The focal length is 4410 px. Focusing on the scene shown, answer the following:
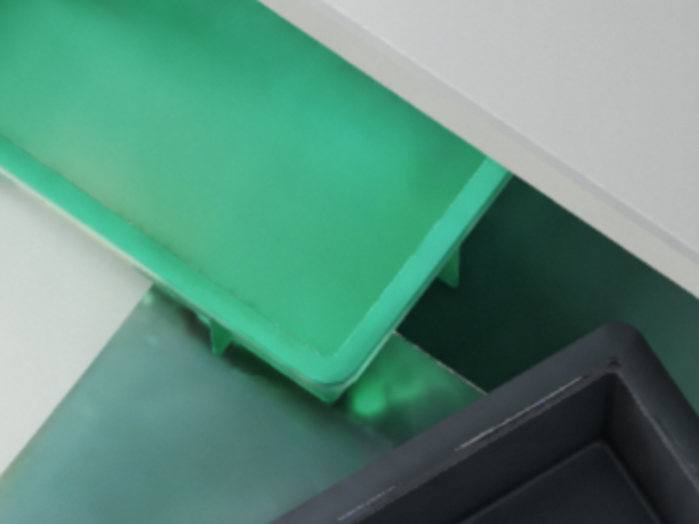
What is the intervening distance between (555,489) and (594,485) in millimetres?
20

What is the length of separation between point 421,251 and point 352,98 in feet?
0.475

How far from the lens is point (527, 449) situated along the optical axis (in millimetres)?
2211

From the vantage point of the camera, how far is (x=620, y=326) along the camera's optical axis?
2.182 m

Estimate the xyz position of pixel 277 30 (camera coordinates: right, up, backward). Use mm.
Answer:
(-38, 123, -2339)

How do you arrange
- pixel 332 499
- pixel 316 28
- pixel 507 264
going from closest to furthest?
pixel 316 28 → pixel 332 499 → pixel 507 264

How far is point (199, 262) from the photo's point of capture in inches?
90.22

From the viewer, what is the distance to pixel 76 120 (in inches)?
91.36

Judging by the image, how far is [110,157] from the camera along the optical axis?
231.3 cm

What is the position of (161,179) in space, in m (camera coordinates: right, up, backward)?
(-0.098, 0.043, -2.308)

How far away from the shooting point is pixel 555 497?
224.3cm

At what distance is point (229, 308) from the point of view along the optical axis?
2.199m

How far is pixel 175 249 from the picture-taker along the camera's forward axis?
2.294 m

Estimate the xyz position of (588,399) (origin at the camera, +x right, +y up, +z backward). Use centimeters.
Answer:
(11.9, -6.9, -220.2)

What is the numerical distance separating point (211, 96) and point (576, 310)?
0.736ft

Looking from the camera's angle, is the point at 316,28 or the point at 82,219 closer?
the point at 316,28

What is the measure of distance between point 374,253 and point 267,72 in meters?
0.117

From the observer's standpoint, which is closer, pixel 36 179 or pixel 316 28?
pixel 316 28

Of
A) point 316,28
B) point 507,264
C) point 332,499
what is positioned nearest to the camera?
point 316,28

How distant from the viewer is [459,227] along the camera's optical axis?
221.4 centimetres

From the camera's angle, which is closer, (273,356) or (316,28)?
(316,28)

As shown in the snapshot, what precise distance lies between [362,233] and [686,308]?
173mm

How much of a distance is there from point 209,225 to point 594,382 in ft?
0.785
